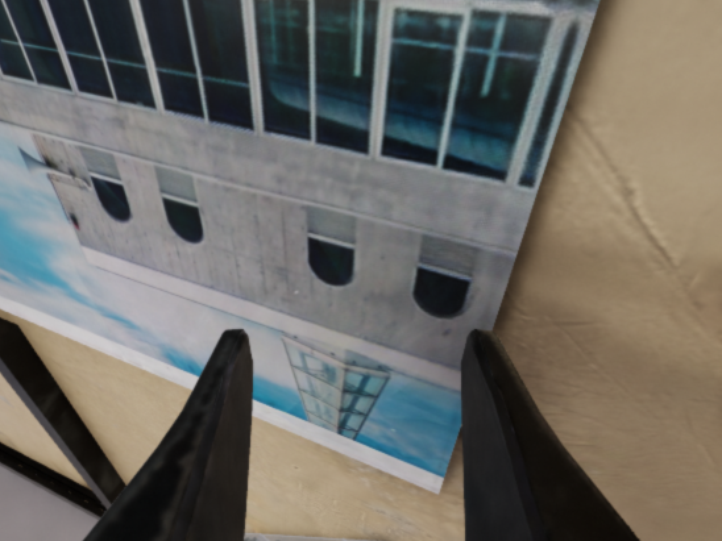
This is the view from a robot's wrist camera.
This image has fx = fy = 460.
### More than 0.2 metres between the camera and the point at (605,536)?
No

